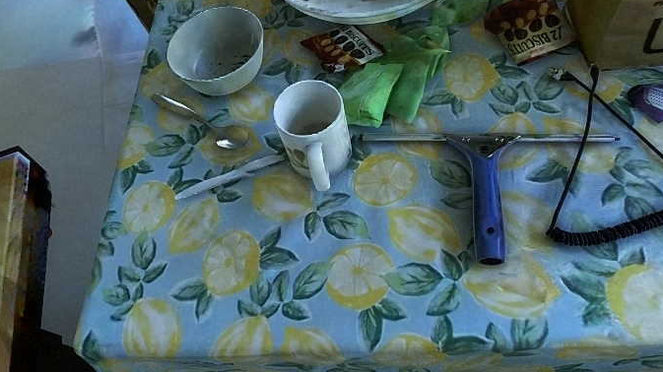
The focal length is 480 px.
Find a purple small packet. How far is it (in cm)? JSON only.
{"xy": [649, 102], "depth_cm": 57.1}
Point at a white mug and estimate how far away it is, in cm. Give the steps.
Position in the image: (325, 144)
Edges: (296, 82), (335, 175)
Apparent size = √((335 − 296)² + (175 − 82)²) = 101 px
Physical size ≈ 12.7 cm
Distance = focal length × physical size ÷ apparent size = 480 × 12.7 ÷ 101 = 60.4 cm
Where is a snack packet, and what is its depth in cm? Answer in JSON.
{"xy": [523, 34], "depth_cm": 64.7}
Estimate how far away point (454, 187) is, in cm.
57.6
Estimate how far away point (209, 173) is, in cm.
65.9
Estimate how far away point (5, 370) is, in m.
0.584
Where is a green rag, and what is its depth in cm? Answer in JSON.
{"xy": [419, 61], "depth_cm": 63.5}
